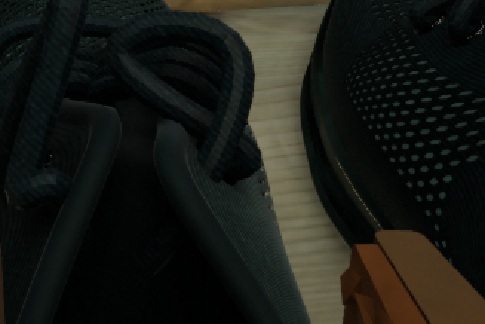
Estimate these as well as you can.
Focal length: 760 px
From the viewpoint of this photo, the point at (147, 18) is 0.120 metres away.
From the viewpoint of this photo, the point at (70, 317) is 0.117 metres away.
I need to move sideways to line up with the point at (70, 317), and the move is 0.013 metres left.
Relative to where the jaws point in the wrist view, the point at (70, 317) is 0.029 metres down.
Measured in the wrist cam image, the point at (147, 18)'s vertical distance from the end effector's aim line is 0.014 metres up.
